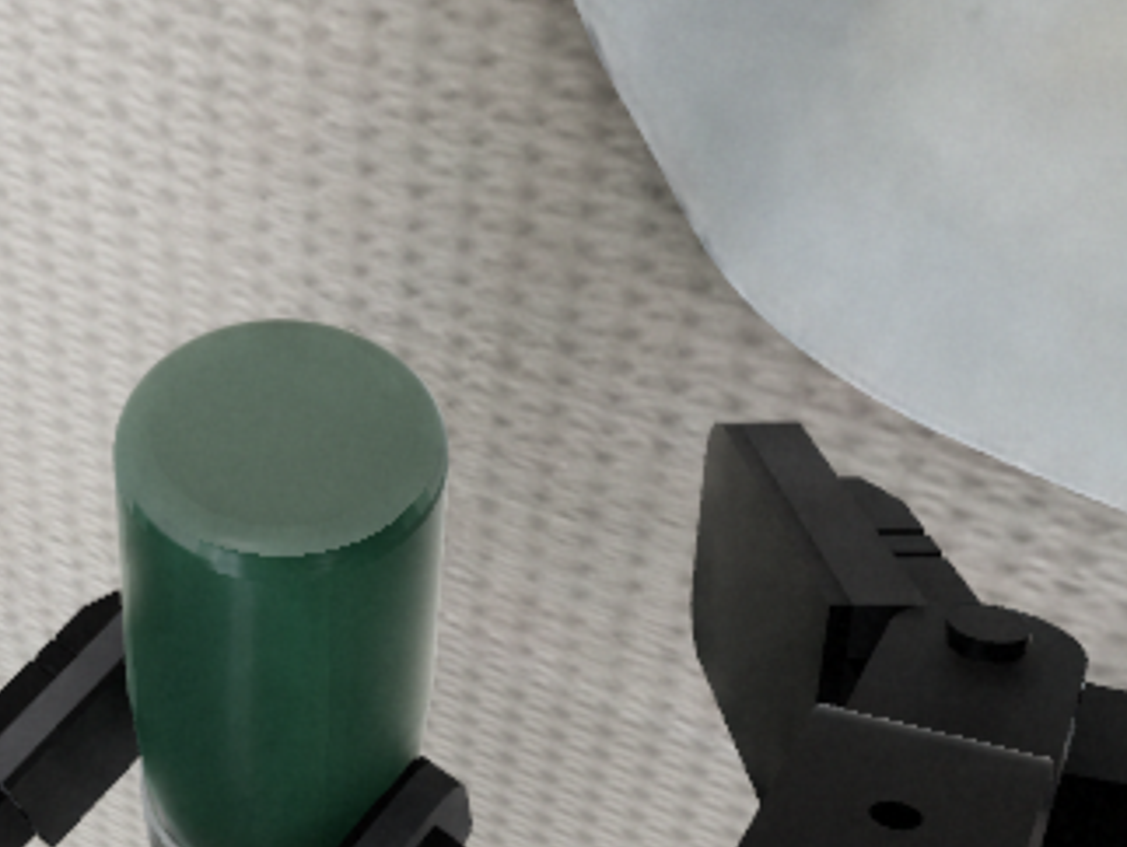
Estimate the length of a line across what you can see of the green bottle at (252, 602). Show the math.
Actual size ≈ 3.6 cm
Endpoints: (122, 602), (441, 602)
Size in the image = 441 − 122 = 319 px
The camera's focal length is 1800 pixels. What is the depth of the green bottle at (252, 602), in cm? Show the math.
Depth = focal length × actual size ÷ size in the image = 1800 × 3.6 ÷ 319 = 20.3 cm
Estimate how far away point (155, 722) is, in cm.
21.5
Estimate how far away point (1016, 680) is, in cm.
10.8
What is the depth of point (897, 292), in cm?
30.7
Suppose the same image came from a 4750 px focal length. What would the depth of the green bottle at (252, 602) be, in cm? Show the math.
Depth = focal length × actual size ÷ size in the image = 4750 × 3.6 ÷ 319 = 53.6 cm
